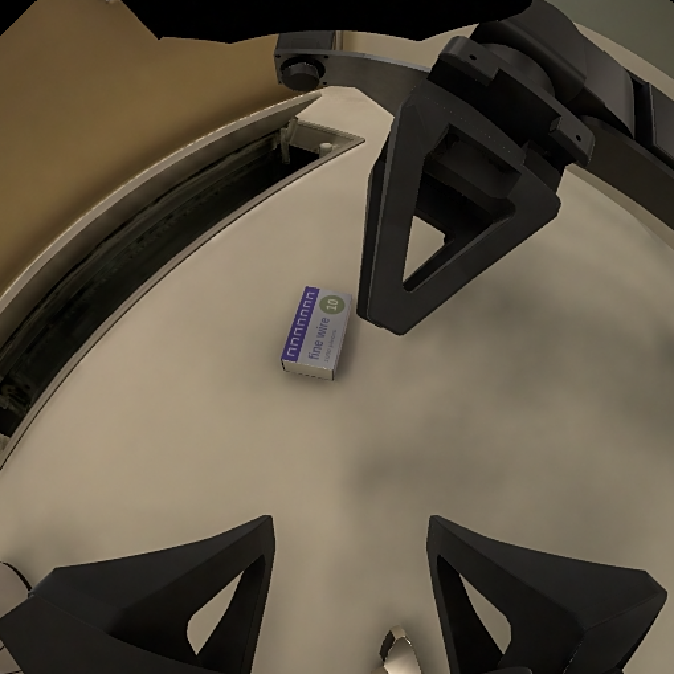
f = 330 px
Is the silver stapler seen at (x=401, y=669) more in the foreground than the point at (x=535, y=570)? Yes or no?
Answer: no
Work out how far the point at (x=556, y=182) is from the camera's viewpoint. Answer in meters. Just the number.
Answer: 0.098
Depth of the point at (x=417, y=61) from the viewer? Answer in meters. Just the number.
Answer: 0.372
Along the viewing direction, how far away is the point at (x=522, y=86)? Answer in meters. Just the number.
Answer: 0.076
